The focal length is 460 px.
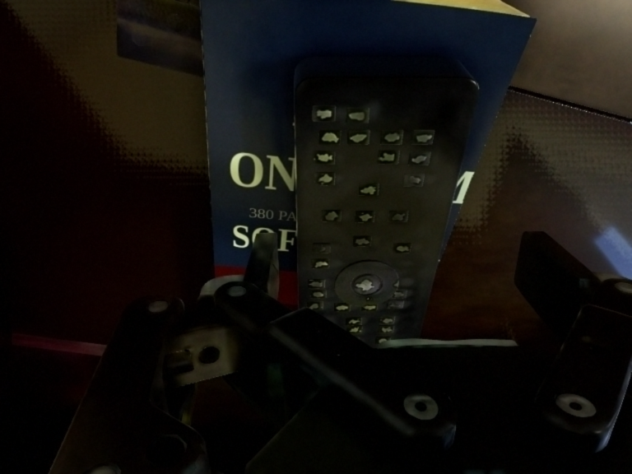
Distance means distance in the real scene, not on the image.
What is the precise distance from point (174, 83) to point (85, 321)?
6.70 inches

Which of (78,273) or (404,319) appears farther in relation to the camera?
(78,273)

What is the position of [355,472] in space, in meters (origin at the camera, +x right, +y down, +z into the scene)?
(0.006, 0.037, 0.071)

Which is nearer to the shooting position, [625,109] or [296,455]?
[296,455]

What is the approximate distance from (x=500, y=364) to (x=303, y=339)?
0.136 ft

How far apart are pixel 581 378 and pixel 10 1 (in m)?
0.214

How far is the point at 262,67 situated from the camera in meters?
0.154

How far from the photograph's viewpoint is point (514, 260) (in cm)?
26.0

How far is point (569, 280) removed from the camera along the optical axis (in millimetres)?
130

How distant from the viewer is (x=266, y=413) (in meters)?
0.108

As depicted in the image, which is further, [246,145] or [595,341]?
[246,145]

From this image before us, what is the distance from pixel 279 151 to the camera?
0.176 metres

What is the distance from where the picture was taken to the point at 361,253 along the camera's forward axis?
18.0 cm

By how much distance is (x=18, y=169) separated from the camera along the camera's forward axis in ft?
0.699

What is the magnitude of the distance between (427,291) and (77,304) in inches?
8.09

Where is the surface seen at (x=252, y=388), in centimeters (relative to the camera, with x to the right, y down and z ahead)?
(-1.6, 3.8, 11.6)

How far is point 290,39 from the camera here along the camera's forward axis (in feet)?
0.488
